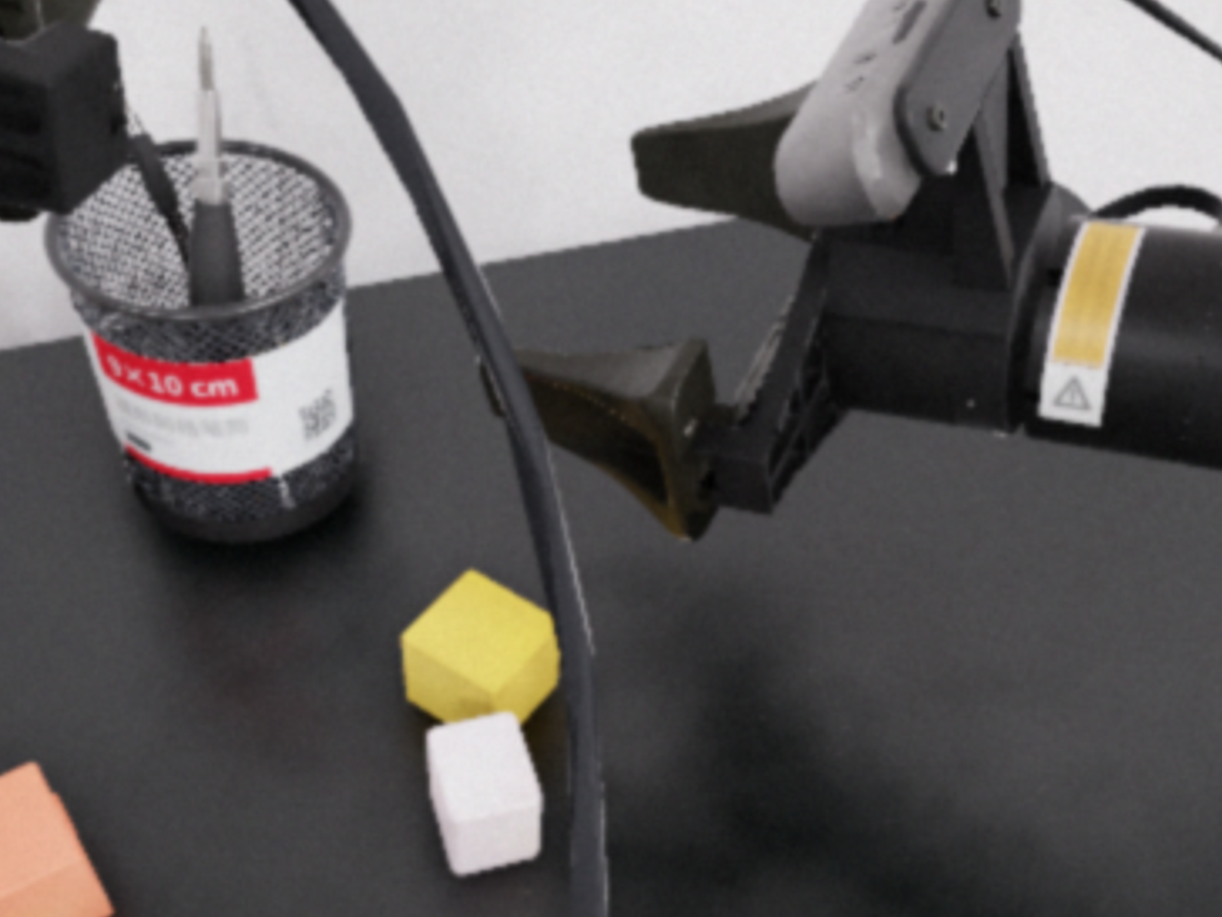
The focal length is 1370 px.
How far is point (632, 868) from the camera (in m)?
0.401
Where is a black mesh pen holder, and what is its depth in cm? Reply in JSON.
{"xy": [307, 441], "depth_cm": 44.5}
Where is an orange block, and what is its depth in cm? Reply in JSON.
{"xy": [11, 861], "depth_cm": 35.0}
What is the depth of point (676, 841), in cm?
40.8
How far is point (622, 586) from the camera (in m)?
0.469
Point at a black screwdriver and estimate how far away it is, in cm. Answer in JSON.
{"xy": [219, 236], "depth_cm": 41.4}
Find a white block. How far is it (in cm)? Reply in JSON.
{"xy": [485, 787], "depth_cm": 37.8}
